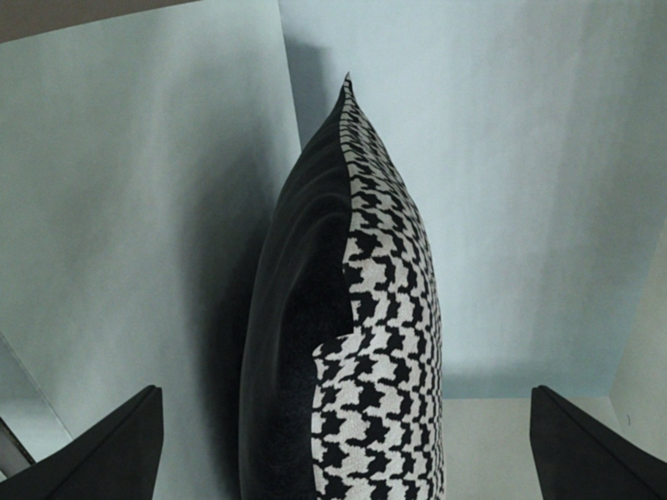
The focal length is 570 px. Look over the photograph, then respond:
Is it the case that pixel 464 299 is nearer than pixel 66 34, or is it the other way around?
pixel 66 34

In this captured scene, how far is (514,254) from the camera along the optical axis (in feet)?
2.35

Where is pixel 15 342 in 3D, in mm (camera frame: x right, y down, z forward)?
(-84, 25, 150)

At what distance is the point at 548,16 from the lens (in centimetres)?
53.6

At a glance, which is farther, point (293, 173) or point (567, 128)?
point (567, 128)

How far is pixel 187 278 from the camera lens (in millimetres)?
276

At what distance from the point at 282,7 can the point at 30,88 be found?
0.43 metres

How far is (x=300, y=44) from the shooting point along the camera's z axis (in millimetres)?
566

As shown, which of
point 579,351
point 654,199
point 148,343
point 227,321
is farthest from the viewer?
point 579,351

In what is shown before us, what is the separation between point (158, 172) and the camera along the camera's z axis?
247 mm

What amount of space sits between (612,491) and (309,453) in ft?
0.50

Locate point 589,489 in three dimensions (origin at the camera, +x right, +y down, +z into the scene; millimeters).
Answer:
(40, 38, 89)

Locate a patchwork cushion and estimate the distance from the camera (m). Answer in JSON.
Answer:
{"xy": [316, 360], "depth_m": 0.177}

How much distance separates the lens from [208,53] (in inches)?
12.76

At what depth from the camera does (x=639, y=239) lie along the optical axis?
692mm

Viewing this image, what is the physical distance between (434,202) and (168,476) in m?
0.50

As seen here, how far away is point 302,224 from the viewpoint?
23.0 centimetres

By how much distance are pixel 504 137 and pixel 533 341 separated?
0.34 m
